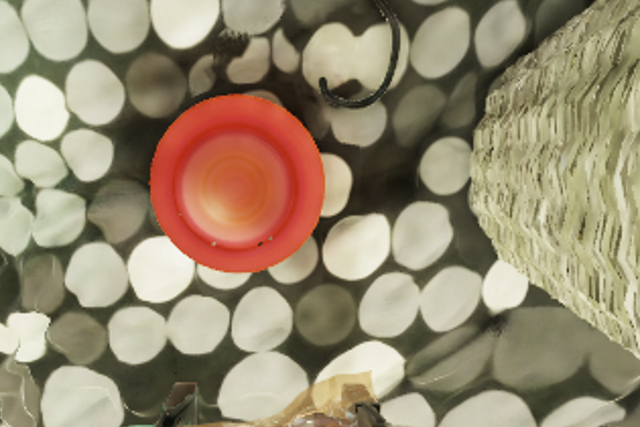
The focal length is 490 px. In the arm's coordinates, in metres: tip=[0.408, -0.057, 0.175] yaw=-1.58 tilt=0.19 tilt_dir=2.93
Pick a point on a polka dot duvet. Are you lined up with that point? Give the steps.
Polka dot duvet: at (47, 259)
Where the gripper would land: (275, 232)
Error right in the image ≈ -0.188 m
Error up in the image ≈ -0.026 m
Image right, in the arm's axes = (cos(yaw), sin(yaw)) = (cos(-1.58), sin(-1.58)) = (-0.009, -1.000)
Image up, in the arm's axes = (-sin(yaw), cos(yaw)) = (1.000, -0.009)
Move = error right × image right + error up × image up = -0.188 × (-0.009, -1.000) + (-0.026) × (1.000, -0.009) = (-0.024, 0.188) m
Target = tip + move = (0.408, -0.057) + (-0.024, 0.188) = (0.384, 0.131) m
Length of the move = √((-0.024)² + 0.188²) = 0.190 m
Lined up (within 0.02 m)? 0.190 ≥ 0.02, so no
